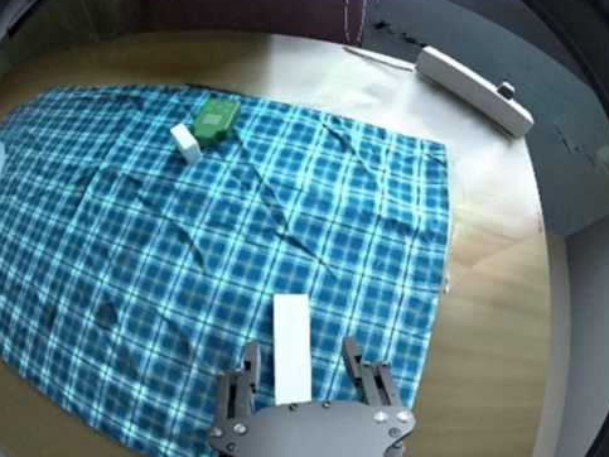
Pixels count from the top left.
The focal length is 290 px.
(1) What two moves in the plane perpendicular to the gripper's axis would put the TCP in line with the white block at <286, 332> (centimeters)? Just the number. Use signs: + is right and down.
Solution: (-0.8, 1.5)
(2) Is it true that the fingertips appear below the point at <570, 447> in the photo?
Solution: no
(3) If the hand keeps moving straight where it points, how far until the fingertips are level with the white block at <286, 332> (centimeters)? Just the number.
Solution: 4.3
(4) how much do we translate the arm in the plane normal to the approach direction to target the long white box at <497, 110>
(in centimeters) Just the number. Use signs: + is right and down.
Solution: (30.5, -20.8)
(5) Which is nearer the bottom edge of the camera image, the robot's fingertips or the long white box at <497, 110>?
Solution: the robot's fingertips
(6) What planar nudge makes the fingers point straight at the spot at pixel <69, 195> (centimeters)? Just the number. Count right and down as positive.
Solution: (-25.9, -9.6)
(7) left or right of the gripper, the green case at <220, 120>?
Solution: left
